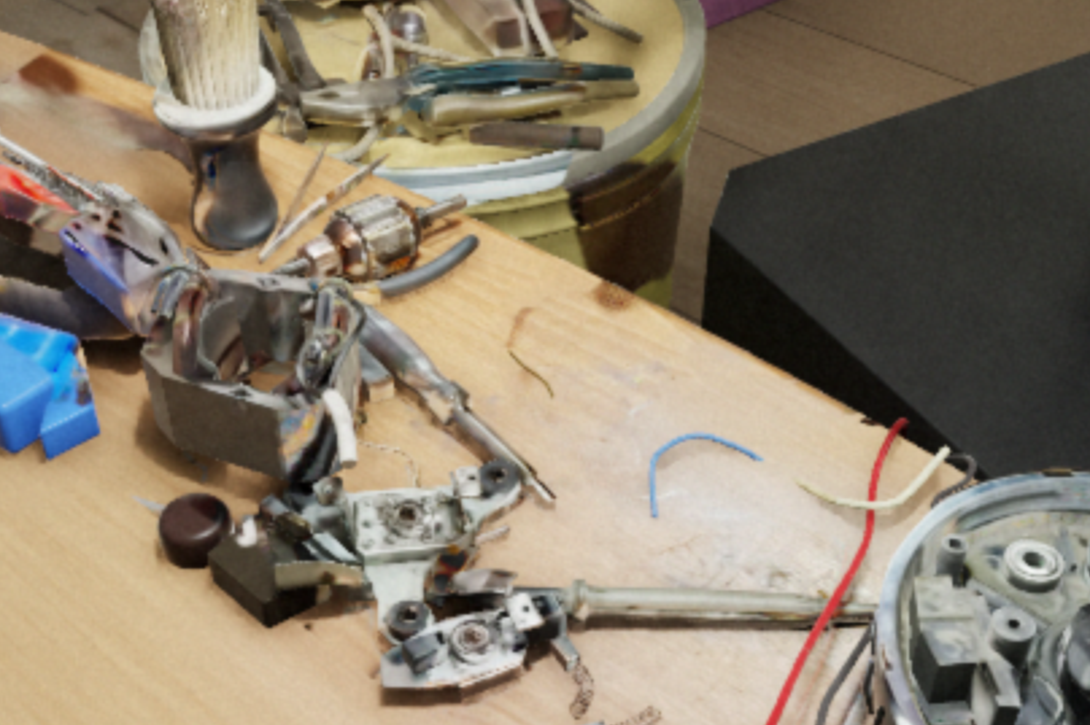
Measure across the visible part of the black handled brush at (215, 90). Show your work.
Physical size ≈ 5.4 cm
Edge pixels: (154, 98), (274, 84)
Apparent size = √((274 − 154)² + (98 − 84)²) = 121 px
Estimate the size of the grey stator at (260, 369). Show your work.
Physical size ≈ 8.7 cm
Edge pixels: (143, 346), (361, 389)
Apparent size = √((361 − 143)² + (389 − 346)²) = 222 px
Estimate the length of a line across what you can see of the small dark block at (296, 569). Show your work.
Physical size ≈ 3.9 cm
Edge pixels: (254, 617), (328, 535)
Apparent size = √((328 − 254)² + (617 − 535)²) = 110 px
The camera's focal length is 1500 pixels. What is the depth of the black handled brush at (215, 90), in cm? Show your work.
Distance from the camera = focal length × physical size ÷ apparent size = 1500 × 5.4 ÷ 121 = 66.9 cm
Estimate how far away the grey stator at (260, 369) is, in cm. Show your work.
Distance from the camera = focal length × physical size ÷ apparent size = 1500 × 8.7 ÷ 222 = 58.8 cm
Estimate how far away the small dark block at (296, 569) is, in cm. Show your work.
Distance from the camera = focal length × physical size ÷ apparent size = 1500 × 3.9 ÷ 110 = 53.2 cm
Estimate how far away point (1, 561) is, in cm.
57.3
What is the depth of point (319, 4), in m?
1.05
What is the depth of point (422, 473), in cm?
60.5
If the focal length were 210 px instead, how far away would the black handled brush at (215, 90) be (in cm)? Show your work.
Distance from the camera = focal length × physical size ÷ apparent size = 210 × 5.4 ÷ 121 = 9.4 cm
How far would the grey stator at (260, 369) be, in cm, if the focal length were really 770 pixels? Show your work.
Distance from the camera = focal length × physical size ÷ apparent size = 770 × 8.7 ÷ 222 = 30.2 cm
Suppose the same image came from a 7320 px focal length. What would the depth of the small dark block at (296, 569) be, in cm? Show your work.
Distance from the camera = focal length × physical size ÷ apparent size = 7320 × 3.9 ÷ 110 = 259.5 cm
